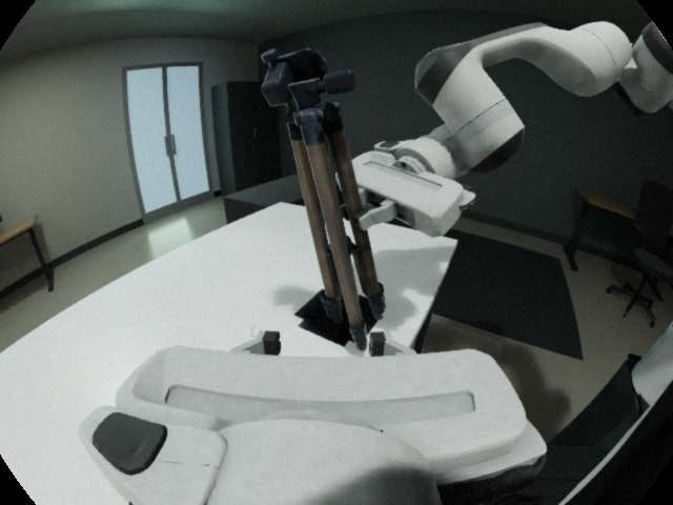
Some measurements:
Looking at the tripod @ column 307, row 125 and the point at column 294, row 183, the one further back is the point at column 294, row 183.
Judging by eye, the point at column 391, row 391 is 110 millimetres from the camera.
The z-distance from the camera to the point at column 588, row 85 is 216 millimetres.
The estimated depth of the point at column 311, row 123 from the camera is 225 millimetres.
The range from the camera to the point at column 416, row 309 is 541 millimetres.
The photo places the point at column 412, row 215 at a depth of 313 millimetres.
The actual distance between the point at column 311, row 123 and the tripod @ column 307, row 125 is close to 4 millimetres.
